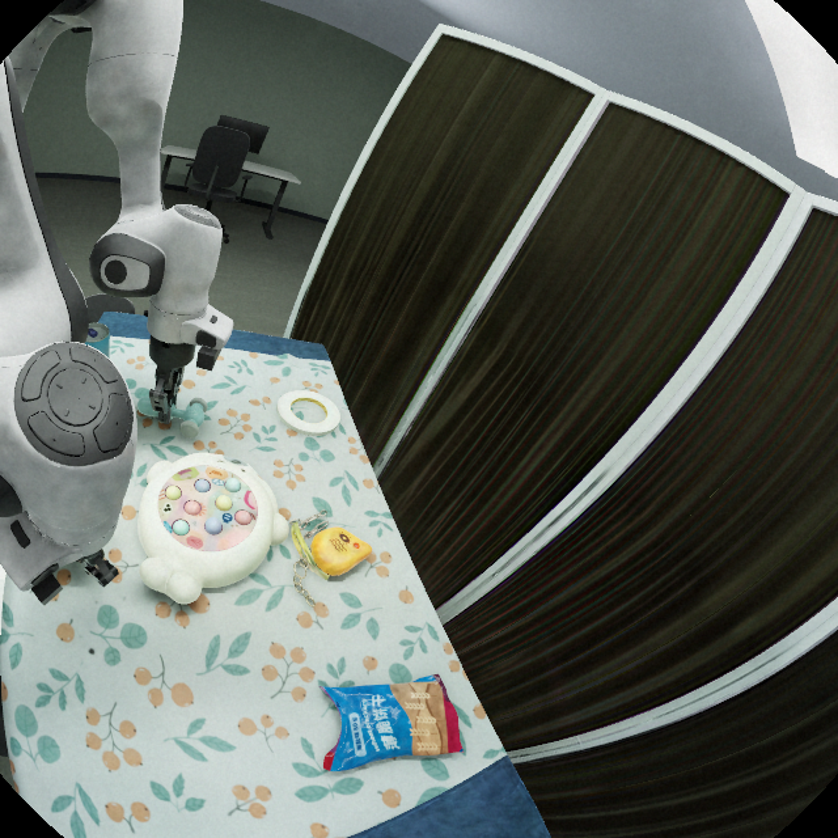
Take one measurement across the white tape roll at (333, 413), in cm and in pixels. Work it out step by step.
True span: about 12.8 cm
Opposite edges: (277, 402), (337, 422)
Span in pixels = sqrt((337 - 277)^2 + (422 - 402)^2) = 63 px
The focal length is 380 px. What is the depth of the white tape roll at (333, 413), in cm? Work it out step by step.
Distance from the camera = focal length * true span / span in pixels = 380 * 12.8 / 63 = 77.2 cm
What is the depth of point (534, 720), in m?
0.657
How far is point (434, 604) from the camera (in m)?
1.235
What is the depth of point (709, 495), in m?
0.534
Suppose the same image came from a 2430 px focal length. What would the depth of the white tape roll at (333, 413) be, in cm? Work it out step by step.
Distance from the camera = focal length * true span / span in pixels = 2430 * 12.8 / 63 = 493.7 cm
